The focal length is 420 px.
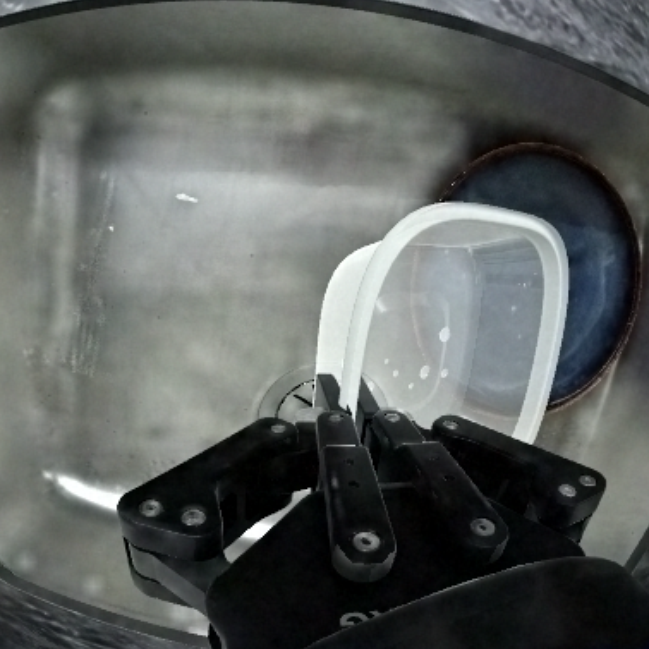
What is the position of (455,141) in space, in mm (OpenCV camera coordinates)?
(103, -136, 284)

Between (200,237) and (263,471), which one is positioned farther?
(200,237)

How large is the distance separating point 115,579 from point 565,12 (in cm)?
48.1

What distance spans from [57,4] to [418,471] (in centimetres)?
24.4

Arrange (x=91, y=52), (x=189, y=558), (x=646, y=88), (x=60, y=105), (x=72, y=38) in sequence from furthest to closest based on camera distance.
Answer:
(x=60, y=105), (x=91, y=52), (x=72, y=38), (x=646, y=88), (x=189, y=558)

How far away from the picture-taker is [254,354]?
0.326 metres

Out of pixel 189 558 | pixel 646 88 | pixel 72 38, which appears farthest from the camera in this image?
pixel 72 38

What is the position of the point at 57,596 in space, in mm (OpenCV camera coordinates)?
(-197, 217, 226)

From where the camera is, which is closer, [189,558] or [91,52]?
[189,558]

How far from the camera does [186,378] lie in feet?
1.089

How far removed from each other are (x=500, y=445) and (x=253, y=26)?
222mm

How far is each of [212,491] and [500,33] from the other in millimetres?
210

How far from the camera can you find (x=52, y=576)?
0.803ft

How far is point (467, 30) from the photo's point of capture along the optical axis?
0.498 feet

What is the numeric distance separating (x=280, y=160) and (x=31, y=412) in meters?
0.307

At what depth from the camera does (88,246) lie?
0.293m

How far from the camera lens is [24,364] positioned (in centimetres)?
28.8

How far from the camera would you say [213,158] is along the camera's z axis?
0.283 m

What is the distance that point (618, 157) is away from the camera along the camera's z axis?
0.267 meters

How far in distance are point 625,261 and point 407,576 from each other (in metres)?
0.349

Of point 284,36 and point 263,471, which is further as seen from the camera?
point 284,36

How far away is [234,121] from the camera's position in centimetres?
27.6

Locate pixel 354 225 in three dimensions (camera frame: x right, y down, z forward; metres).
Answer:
(0.023, -0.073, 0.302)
